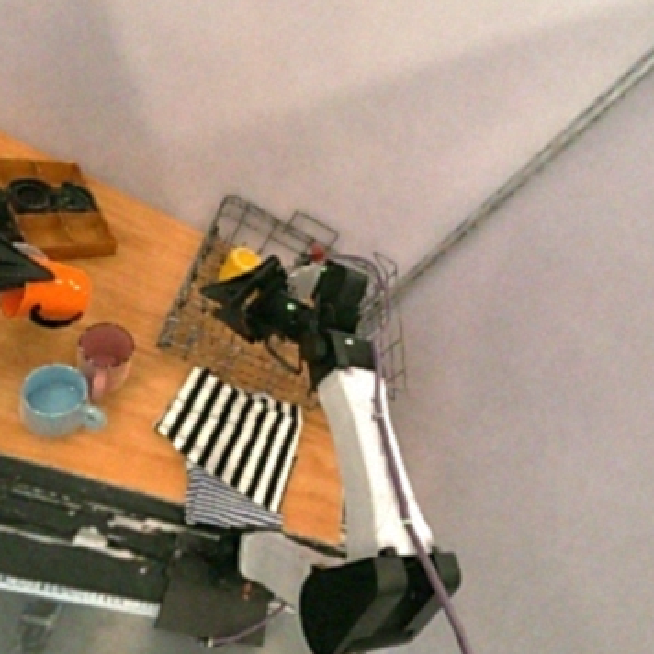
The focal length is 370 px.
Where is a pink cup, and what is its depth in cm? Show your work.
Location: (101, 346)
Edge pixels: (105, 323), (105, 393)
Span in pixels = 393 - 323 = 70 px
Real span: about 12.9 cm
Depth = focal length * real span / span in pixels = 370 * 12.9 / 70 = 68.2 cm
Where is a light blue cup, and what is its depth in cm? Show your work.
Location: (46, 395)
Edge pixels: (53, 363), (66, 433)
Span in pixels = sqrt((66 - 53)^2 + (433 - 363)^2) = 71 px
Real span: about 11.9 cm
Depth = focal length * real span / span in pixels = 370 * 11.9 / 71 = 62.0 cm
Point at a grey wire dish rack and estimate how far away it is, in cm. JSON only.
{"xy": [204, 256], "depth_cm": 94.0}
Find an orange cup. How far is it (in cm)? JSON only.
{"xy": [46, 313], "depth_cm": 49.2}
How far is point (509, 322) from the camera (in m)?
0.687
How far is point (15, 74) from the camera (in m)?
0.801
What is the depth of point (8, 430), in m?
0.599
